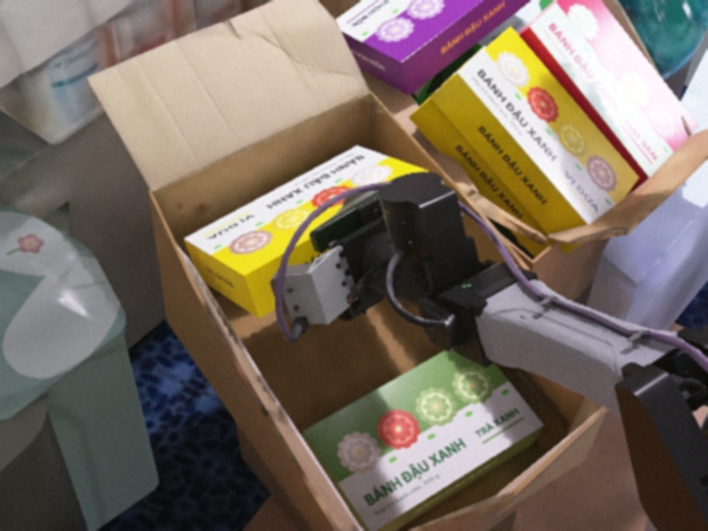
Q1. Estimate the distance between the camera and the yellow product box located at (486,100). I need it in centimetres.
A1. about 113.3 centimeters

Q2. How far into the scene is the red product box located at (634,101), counting from the camera in centimetres?
A2. about 126.0 centimeters

Q3. Please estimate the real-world length of the yellow product box located at (486,100), taking its longest visible dimension. I need it in centimetres.
A3. about 22.4 centimeters

Q4. How far is the red product box located at (634,101) located from the yellow product box located at (486,100) in centimetres?
A4. about 23.3 centimeters

